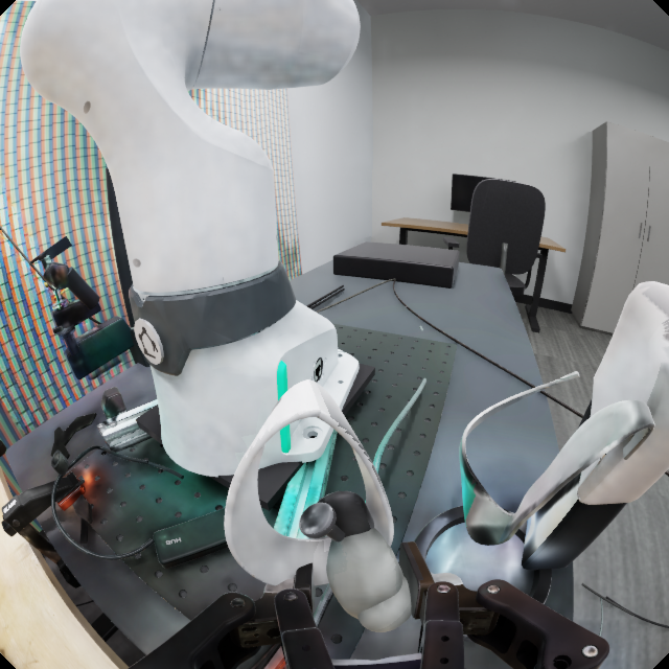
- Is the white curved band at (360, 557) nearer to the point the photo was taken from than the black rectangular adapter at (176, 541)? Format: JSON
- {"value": true}
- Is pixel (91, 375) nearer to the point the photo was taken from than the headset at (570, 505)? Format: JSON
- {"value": false}
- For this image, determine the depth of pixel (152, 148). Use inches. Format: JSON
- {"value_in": 5.1}
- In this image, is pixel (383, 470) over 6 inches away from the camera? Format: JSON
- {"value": true}
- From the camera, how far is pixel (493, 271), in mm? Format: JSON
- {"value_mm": 949}
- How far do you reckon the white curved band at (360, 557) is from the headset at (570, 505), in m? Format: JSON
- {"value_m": 0.126}
